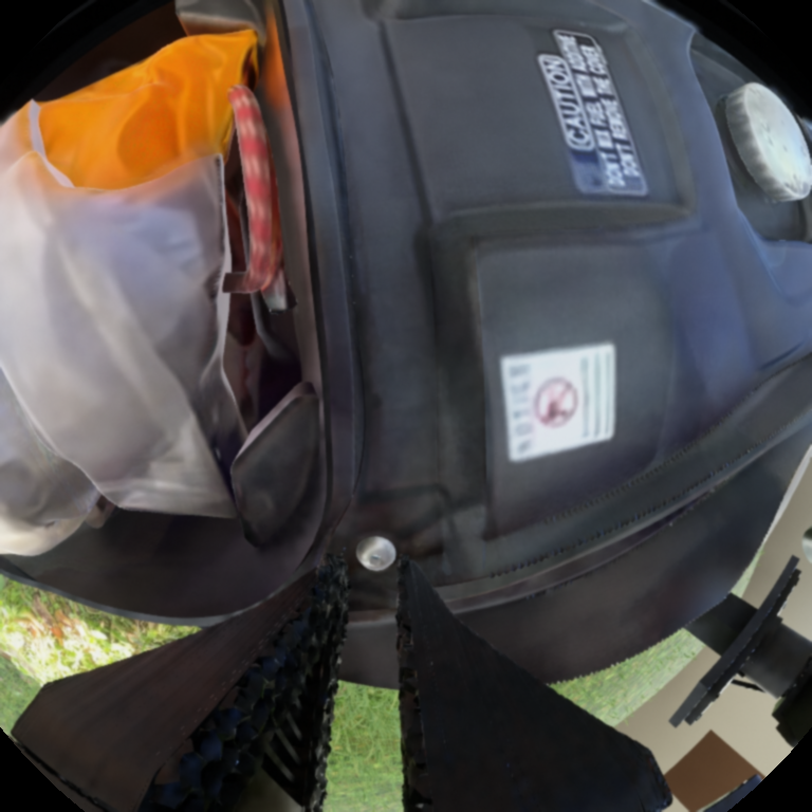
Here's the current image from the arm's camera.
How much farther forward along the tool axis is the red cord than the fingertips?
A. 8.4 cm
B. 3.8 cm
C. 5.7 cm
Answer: C
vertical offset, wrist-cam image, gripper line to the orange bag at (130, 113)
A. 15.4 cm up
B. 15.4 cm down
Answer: A
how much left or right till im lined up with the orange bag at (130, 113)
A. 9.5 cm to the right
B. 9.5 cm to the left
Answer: B
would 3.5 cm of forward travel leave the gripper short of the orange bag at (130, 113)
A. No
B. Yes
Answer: A
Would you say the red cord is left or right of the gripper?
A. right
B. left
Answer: B
